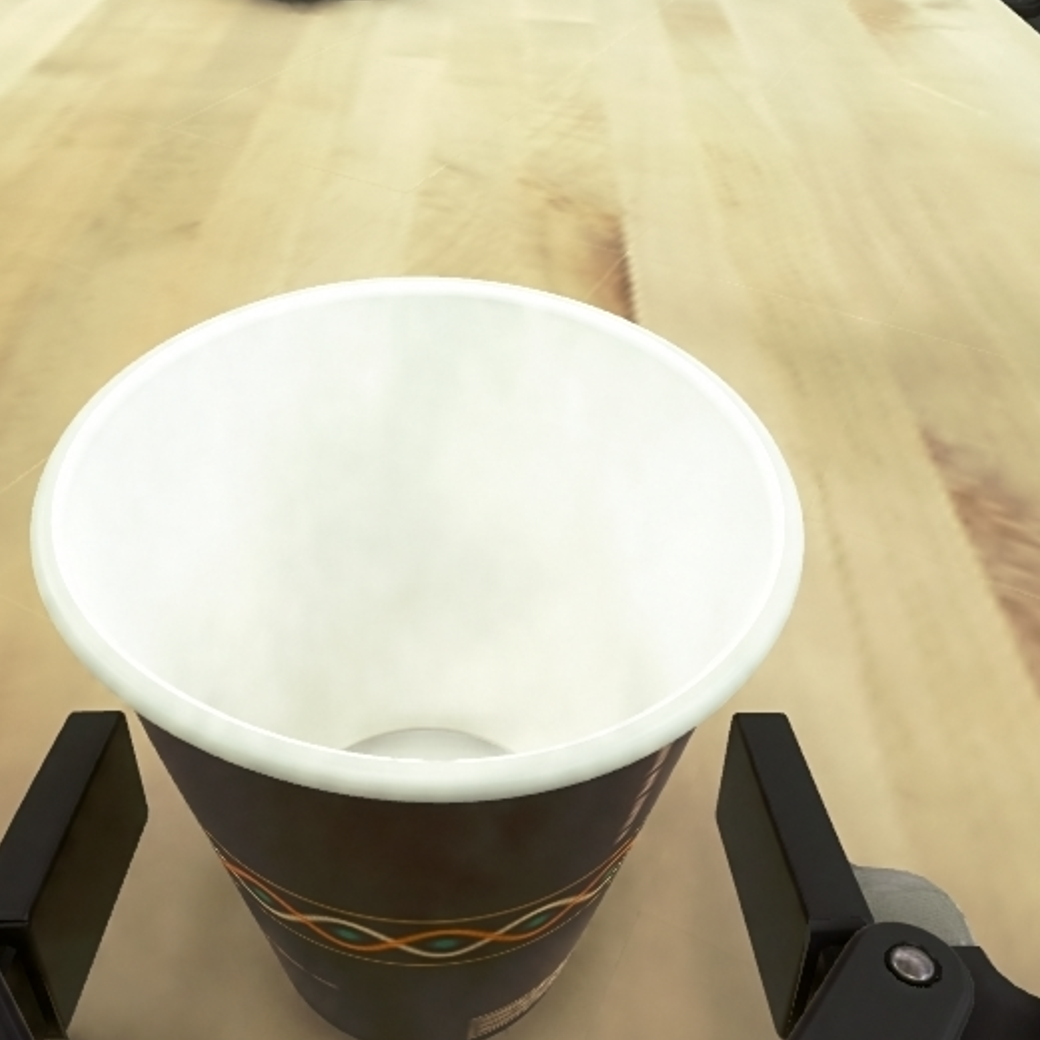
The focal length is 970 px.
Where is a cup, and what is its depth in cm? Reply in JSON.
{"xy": [454, 777], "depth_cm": 8.5}
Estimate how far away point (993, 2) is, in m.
0.648
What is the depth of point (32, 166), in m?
0.418
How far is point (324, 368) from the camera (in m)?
0.150
